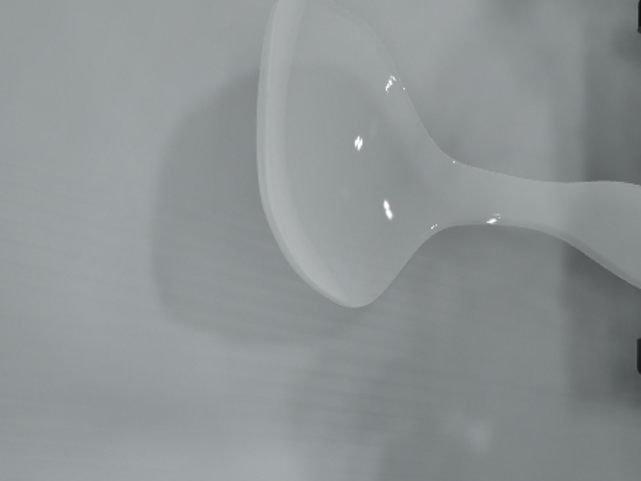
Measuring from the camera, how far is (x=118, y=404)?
0.572 m

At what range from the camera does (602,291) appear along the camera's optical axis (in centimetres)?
64.4

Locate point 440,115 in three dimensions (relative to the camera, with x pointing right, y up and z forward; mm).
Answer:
(24, 25, 630)

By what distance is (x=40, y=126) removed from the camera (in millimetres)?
576

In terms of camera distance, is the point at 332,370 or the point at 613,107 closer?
the point at 332,370

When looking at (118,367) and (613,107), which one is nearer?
(118,367)

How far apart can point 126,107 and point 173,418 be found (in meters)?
0.059

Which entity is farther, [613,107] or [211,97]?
[613,107]

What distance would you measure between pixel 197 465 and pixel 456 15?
11.7 cm

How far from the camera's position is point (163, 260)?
58.5 cm

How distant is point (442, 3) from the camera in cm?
63.7

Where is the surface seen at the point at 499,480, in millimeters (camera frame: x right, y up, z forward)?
(35, -47, 618)

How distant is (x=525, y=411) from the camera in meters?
0.626

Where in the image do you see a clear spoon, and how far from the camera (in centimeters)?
[333,153], 60.9 centimeters

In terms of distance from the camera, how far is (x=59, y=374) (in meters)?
0.566

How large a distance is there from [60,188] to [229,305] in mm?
41

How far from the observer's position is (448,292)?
62.1cm

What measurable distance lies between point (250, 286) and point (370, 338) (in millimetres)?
29
